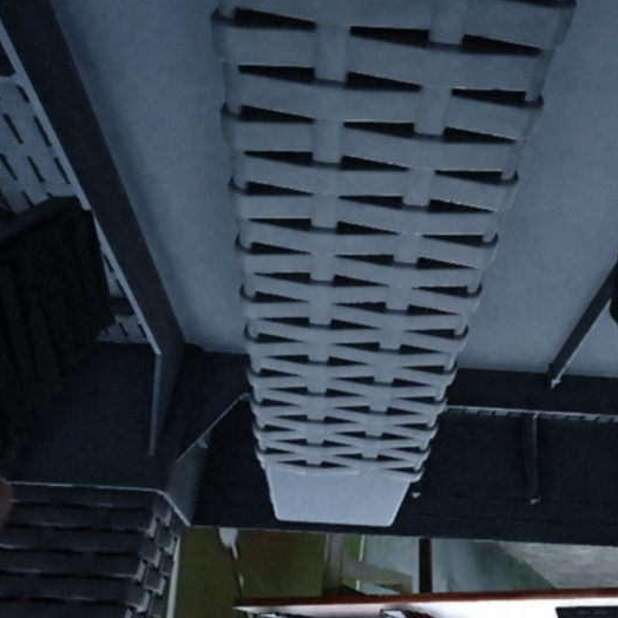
[request] Is the gripper going to be short of point (569, 37) even after moving 20 cm in the direction it points?
[reply] No
[request] Which side of the fingers is point (597, 539) on, and how far over? A rough figure will do.
[reply] Right: 12 cm
[request] To aim at point (569, 37), must I shift up or down in what my camera sees?
[reply] Up
